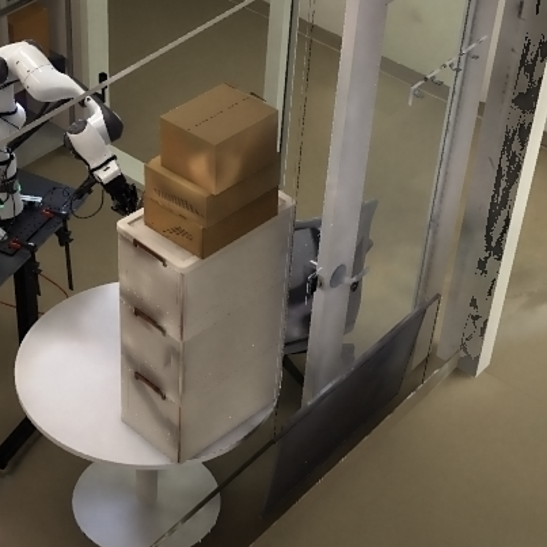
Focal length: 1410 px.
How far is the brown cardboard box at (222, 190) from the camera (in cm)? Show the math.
Actual size ≈ 36.4 cm
Opposite edges: (145, 192), (271, 189)
Apparent size = √((271 − 145)² + (192 − 189)²) = 126 px
Distance from the camera = focal length × actual size / apparent size = 1410 × 36.4 / 126 = 407.3 cm
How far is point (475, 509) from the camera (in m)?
5.422
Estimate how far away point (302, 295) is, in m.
5.310
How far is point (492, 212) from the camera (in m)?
5.429
